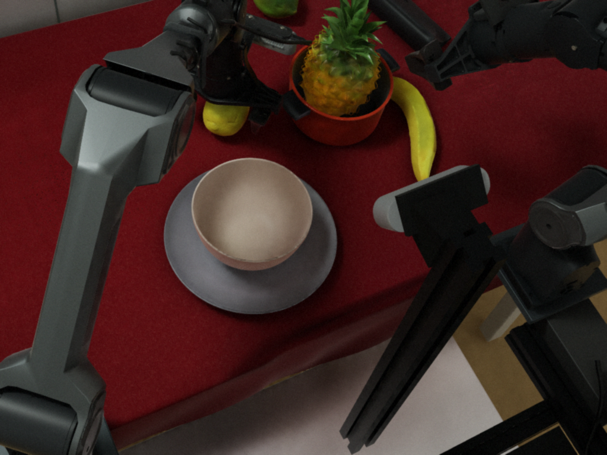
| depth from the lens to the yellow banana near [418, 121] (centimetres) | 118.7 |
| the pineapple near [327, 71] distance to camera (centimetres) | 111.7 |
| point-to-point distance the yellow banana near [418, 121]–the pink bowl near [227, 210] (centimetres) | 30.6 |
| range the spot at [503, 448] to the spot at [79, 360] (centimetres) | 53.1 |
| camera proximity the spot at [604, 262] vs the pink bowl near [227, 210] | pink bowl near [227, 210] |
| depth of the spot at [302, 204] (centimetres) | 105.8 |
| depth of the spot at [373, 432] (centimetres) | 92.5 |
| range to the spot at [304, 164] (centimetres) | 116.8 |
